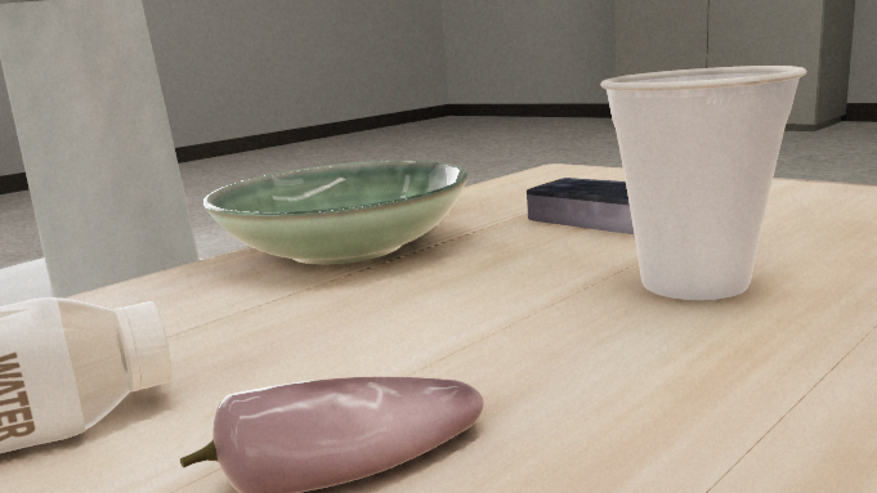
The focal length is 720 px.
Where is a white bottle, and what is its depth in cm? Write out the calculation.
Position in the image: (86, 372)
Edge pixels: (16, 302), (49, 442)
Size in pixels = sqrt((49 - 16)^2 + (442 - 302)^2) = 144 px
Real size ≈ 6.3 cm
Depth = focal length * real size / size in pixels = 720 * 6.3 / 144 = 31.5 cm
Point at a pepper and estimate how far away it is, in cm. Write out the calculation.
Position in the image: (305, 456)
Edge pixels: (184, 456), (484, 406)
Size in pixels = sqrt((484 - 184)^2 + (456 - 406)^2) = 304 px
Real size ≈ 11.1 cm
Depth = focal length * real size / size in pixels = 720 * 11.1 / 304 = 26.3 cm
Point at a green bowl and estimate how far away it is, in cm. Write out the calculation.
Position in the image: (286, 227)
Edge pixels: (219, 224), (455, 203)
Size in pixels = sqrt((455 - 219)^2 + (224 - 203)^2) = 237 px
Real size ≈ 16.9 cm
Depth = focal length * real size / size in pixels = 720 * 16.9 / 237 = 51.3 cm
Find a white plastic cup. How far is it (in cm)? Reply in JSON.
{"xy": [678, 183], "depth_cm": 38.5}
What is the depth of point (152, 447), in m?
0.30
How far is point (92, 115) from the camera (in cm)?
78.8
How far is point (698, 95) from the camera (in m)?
0.36
